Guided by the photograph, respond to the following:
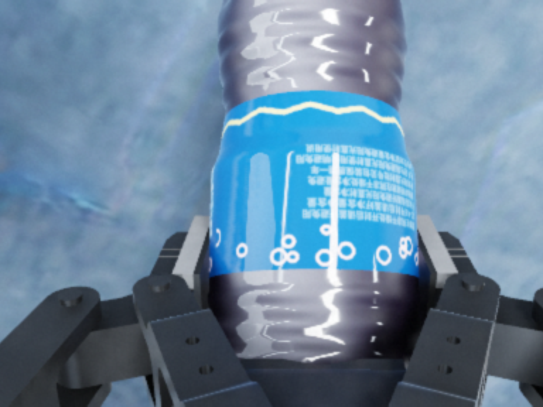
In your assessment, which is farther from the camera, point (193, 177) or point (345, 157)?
point (193, 177)

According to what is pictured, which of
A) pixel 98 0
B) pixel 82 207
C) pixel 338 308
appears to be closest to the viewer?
pixel 338 308

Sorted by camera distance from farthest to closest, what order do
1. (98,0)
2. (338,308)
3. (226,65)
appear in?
(98,0)
(226,65)
(338,308)

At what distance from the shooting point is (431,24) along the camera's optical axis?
0.866 ft

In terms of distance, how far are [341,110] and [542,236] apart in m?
0.203

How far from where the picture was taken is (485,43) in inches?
10.67

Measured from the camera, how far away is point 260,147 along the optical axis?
15.2 centimetres

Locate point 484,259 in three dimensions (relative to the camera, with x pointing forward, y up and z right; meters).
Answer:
(0.311, -0.028, 0.106)

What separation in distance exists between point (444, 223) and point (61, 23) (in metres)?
0.189

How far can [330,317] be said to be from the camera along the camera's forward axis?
0.456ft

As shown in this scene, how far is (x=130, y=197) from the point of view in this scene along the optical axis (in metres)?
0.267

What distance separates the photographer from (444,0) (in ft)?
0.858

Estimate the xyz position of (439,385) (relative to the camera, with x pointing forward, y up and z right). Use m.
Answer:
(0.102, -0.030, 0.027)

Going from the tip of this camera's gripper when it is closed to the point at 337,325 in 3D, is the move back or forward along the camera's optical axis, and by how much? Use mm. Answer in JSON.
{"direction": "back", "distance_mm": 46}

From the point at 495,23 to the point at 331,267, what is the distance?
0.178 metres

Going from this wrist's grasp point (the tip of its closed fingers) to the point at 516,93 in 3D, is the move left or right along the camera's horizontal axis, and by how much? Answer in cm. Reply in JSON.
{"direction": "right", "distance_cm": 9.9}

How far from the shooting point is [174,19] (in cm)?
24.5

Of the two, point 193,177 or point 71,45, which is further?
point 193,177

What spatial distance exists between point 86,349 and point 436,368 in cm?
7.4

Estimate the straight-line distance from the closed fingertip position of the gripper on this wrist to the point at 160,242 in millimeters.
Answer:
110

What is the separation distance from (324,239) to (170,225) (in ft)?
0.470

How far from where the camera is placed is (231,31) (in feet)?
0.548

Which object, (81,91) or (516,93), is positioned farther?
(516,93)

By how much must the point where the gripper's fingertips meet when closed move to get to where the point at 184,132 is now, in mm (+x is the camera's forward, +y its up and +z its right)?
(77, 43, -47)

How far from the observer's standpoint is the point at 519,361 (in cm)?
13.7

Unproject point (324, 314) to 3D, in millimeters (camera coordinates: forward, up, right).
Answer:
(139, -25, 12)

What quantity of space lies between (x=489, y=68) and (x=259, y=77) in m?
0.156
